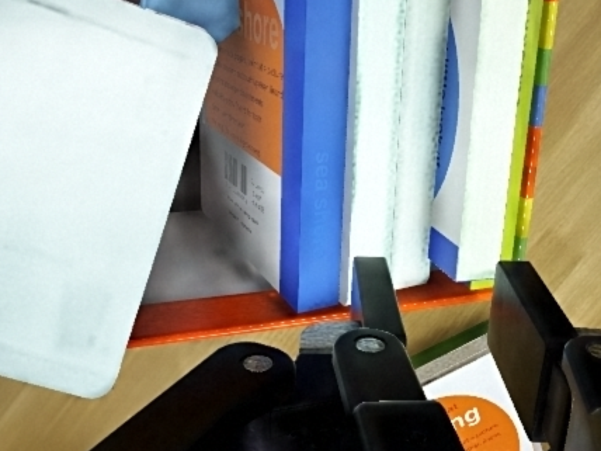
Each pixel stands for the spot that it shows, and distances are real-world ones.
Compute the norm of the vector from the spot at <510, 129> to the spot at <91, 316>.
11.5 centimetres
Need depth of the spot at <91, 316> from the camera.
18.7 centimetres
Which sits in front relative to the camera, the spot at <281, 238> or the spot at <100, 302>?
The spot at <100, 302>
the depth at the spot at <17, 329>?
18.2 centimetres
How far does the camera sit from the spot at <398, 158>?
20.6 centimetres
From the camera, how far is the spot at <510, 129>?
19.5 centimetres
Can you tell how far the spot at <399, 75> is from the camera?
19.7 centimetres
